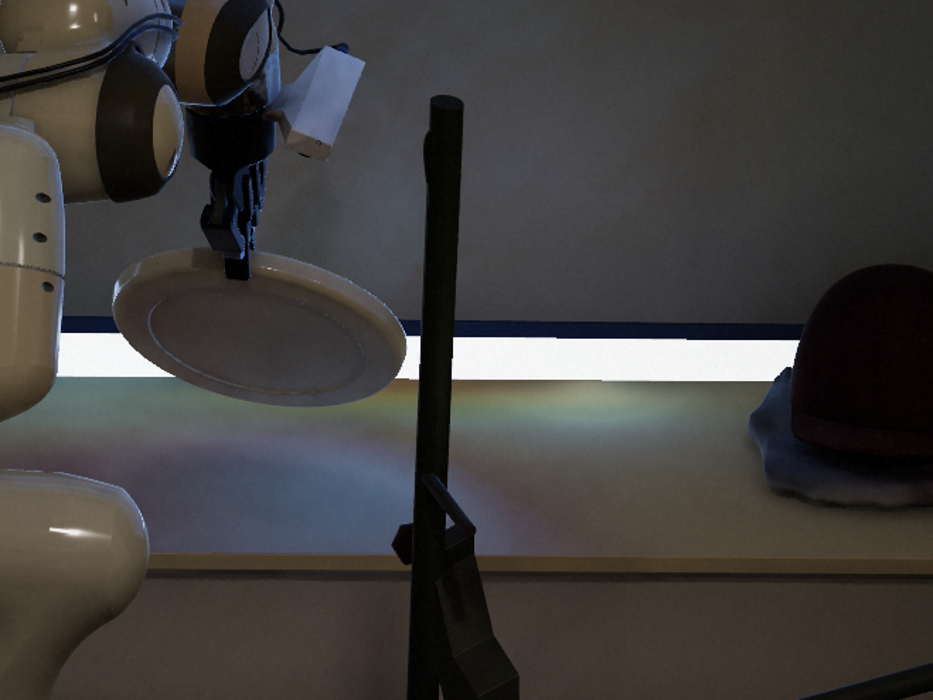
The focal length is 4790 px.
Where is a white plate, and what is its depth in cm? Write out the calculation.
Pixel: (336, 353)
Edge pixels: (113, 298), (406, 356)
Apparent size = sqrt((406 - 113)^2 + (356 - 298)^2) = 299 px
Real size: about 26.1 cm
Distance = focal length * real size / apparent size = 4790 * 26.1 / 299 = 418.1 cm
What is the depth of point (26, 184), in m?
3.391
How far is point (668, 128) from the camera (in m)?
4.431
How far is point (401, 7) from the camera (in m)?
4.386
